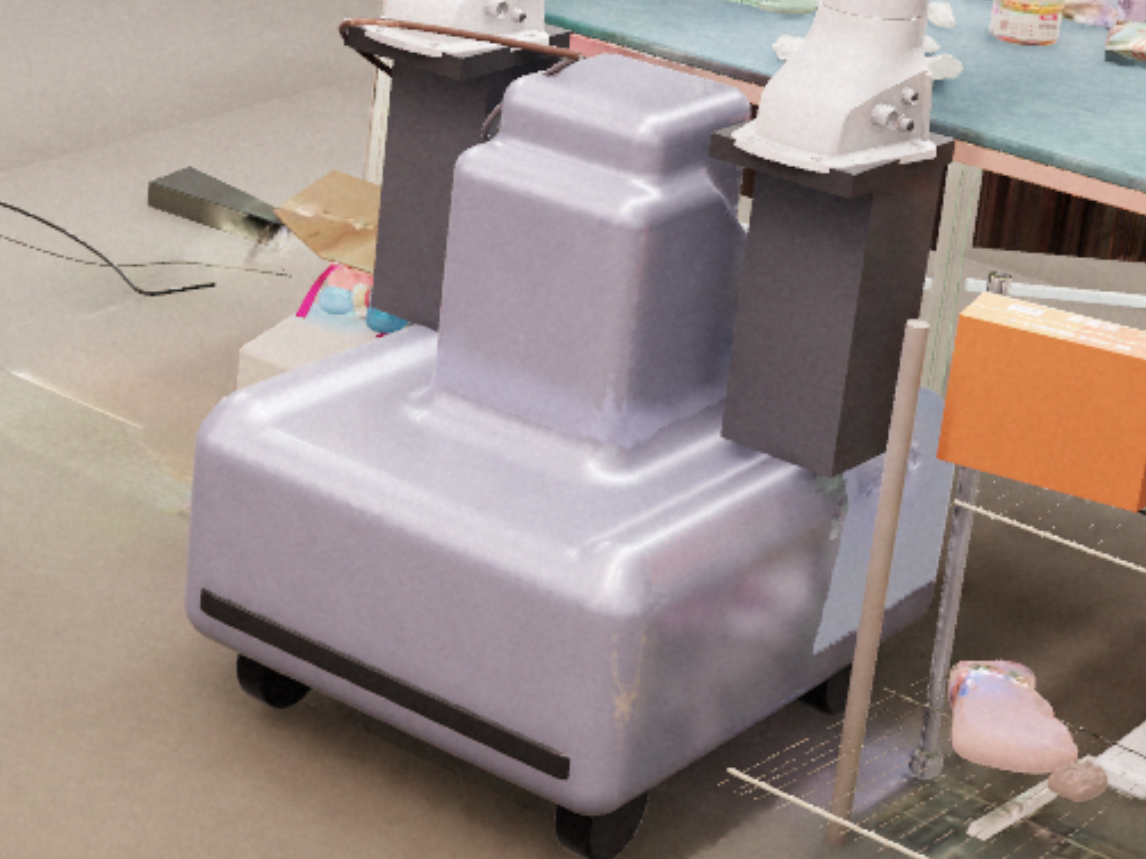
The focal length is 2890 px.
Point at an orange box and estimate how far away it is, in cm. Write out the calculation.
Pixel: (1122, 438)
Edge pixels: (1046, 487), (1088, 317)
Apparent size = √((1088 − 1046)² + (487 − 317)²) = 175 px
Actual size ≈ 18.1 cm
Depth = focal length × actual size ÷ apparent size = 2890 × 18.1 ÷ 175 = 298.9 cm
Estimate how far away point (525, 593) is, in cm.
290.4
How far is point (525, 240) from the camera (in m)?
3.072
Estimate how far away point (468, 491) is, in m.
3.019
